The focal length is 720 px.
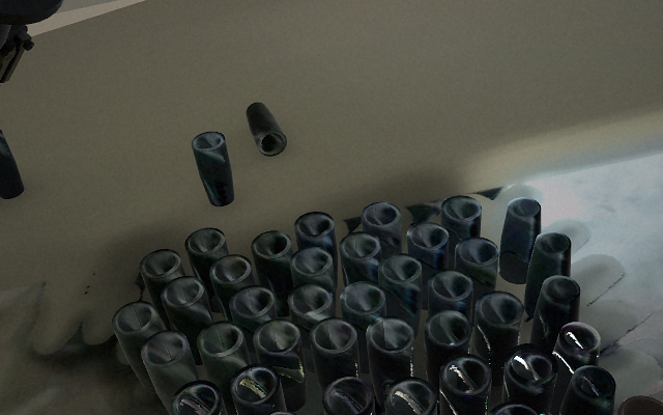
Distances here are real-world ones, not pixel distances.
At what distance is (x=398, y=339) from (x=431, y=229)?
0.075m

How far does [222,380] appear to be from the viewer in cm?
36.4

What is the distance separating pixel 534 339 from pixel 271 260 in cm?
14.9

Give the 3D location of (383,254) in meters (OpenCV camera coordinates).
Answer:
(0.031, 0.028, 0.427)

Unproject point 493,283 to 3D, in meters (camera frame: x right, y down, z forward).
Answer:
(0.090, 0.042, 0.396)

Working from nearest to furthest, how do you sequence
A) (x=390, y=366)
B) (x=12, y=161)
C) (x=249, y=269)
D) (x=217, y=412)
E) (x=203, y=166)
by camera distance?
(x=217, y=412) < (x=390, y=366) < (x=249, y=269) < (x=203, y=166) < (x=12, y=161)

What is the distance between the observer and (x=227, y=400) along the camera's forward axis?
1.236 feet

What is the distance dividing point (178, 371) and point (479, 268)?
165mm

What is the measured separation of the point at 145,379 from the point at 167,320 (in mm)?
41

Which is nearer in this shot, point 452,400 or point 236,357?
point 452,400

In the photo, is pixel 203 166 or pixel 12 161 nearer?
pixel 203 166

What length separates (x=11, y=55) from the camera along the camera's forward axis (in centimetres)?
42.4

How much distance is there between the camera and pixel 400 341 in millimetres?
368

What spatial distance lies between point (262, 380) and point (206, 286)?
9.4 centimetres

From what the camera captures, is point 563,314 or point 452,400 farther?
point 563,314

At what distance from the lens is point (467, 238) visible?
400mm

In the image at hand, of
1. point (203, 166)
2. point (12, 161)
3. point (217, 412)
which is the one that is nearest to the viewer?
point (217, 412)

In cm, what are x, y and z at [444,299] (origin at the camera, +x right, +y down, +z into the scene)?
(5.8, 4.7, 36.7)

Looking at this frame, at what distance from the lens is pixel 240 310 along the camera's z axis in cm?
38.9

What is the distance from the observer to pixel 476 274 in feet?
1.267

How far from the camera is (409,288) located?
0.381m

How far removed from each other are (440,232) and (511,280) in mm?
65

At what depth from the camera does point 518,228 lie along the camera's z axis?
414 mm
